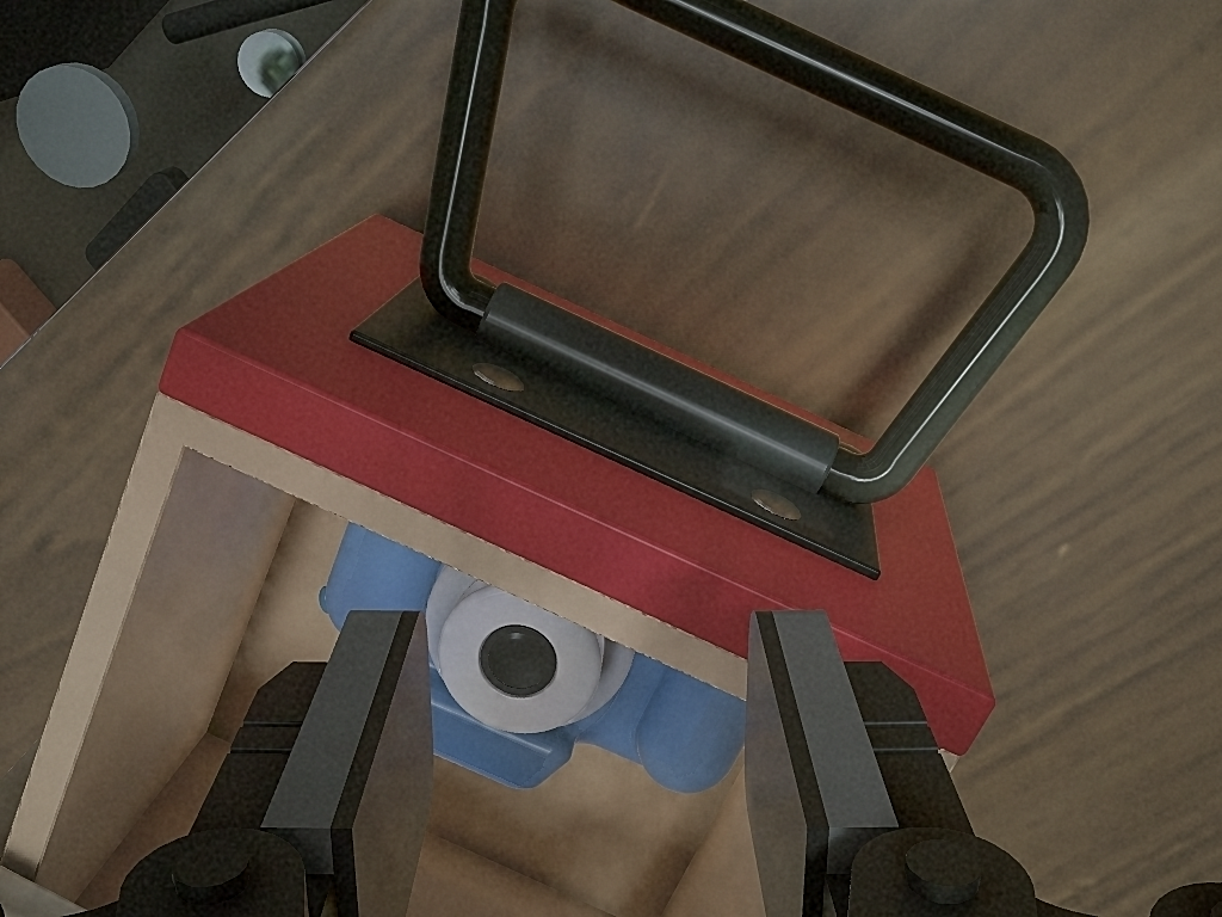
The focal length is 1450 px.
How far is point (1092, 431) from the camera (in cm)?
26.2
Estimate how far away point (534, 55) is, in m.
0.252
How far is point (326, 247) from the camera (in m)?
0.234
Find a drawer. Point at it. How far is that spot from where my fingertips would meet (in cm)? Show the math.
Where the fingertips would meet: at (587, 729), depth ~ 13.7 cm
Drawer: at (434, 401), depth ~ 19.4 cm
Forward = object depth - fingertip depth = 19.4 - 13.7 = 5.7 cm
Right of the fingertips ~ -2.1 cm
Down from the fingertips ~ -3.3 cm
Straight-line distance = sqrt(forward**2 + right**2 + down**2) = sqrt(5.7**2 + (-2.1)**2 + (-3.3)**2) = 6.9 cm
